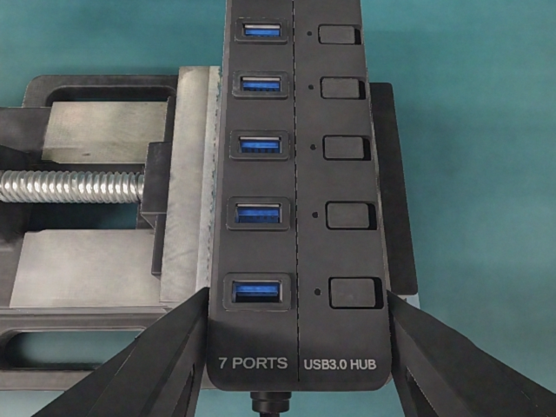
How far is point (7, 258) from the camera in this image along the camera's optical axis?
0.167 metres

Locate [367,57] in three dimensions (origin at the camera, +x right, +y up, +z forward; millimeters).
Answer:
(56, 94, 242)

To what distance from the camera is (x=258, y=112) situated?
0.117 m

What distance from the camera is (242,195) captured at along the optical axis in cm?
10.8

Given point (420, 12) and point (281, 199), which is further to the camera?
point (420, 12)

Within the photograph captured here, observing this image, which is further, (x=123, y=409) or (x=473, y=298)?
(x=473, y=298)

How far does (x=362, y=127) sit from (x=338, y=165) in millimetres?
15

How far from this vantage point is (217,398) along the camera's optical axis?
175 millimetres

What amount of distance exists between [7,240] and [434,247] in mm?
201

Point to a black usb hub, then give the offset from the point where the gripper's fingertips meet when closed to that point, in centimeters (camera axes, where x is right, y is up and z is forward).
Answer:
[299,109], offset (0.2, 5.7, 0.1)

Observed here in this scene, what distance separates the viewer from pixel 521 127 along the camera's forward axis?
22.7cm

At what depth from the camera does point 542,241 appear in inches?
8.02

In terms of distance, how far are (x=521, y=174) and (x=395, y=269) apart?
0.123 m

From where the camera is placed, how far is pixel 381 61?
24.1 centimetres

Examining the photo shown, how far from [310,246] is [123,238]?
9.9cm

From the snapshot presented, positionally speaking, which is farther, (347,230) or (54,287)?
(54,287)

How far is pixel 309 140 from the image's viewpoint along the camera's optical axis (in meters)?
0.114

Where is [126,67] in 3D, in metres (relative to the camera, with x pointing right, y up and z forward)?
(-0.092, 0.086, 0.235)
